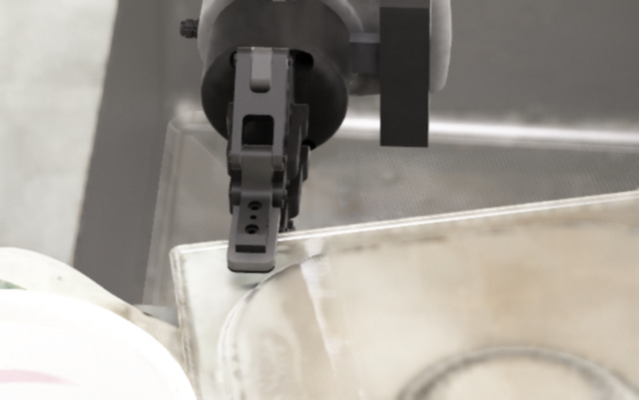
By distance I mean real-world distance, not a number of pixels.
Please estimate how far point [451, 280] lies from point [247, 184]. Answer in a sentence.
Taking depth into account, point [451, 280] and point [247, 184] are 10.9 cm apart.
Does point [488, 25] appear closer to the camera than point [451, 280] in this picture? (Y/N)
N
What's the camera depth reading for point [595, 214]? Answer in a sentence.
In camera coordinates, point [595, 214] has a depth of 106.8 cm.
How far does point [87, 93] lie from the point of view of this shot? Answer in a sentence.
The distance between the lens and point [87, 93] is 117.9 cm.
How far is point [28, 229] from me, looking through this camera? Answer in a sentence.
The image puts point [28, 229] at a depth of 109.0 cm.
distance point [337, 99] and point [595, 214]
Answer in a sentence.
The direct distance between point [337, 99] and point [595, 214] works out to 14.8 cm.
Find the distance between point [28, 229] and point [87, 93]. Answer in a sentence.
The distance separating point [28, 229] and point [87, 93] is roughly 11.4 cm.
